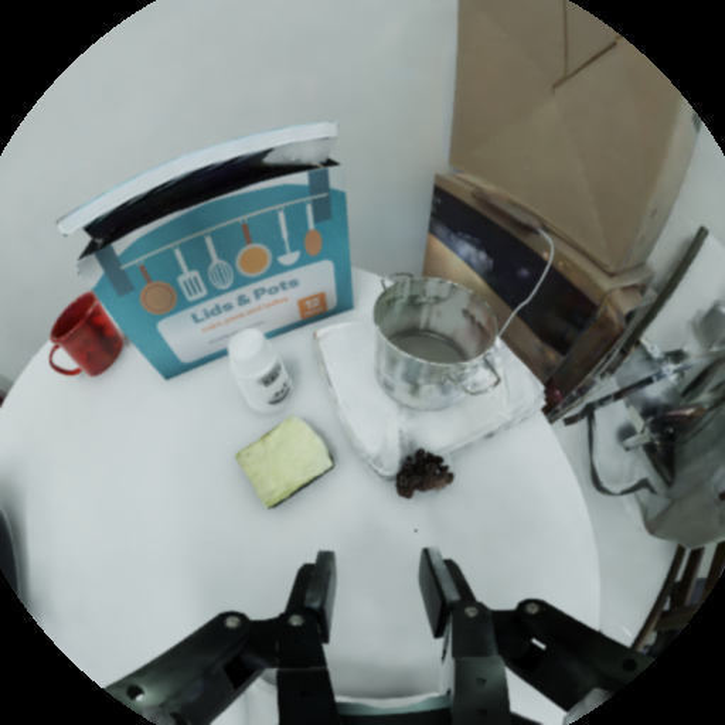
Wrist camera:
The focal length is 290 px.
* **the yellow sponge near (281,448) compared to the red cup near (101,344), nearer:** yellow sponge
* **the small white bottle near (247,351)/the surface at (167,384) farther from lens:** surface at (167,384)
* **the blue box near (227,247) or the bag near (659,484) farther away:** bag
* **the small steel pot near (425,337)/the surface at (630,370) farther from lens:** surface at (630,370)
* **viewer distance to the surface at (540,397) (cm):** 23
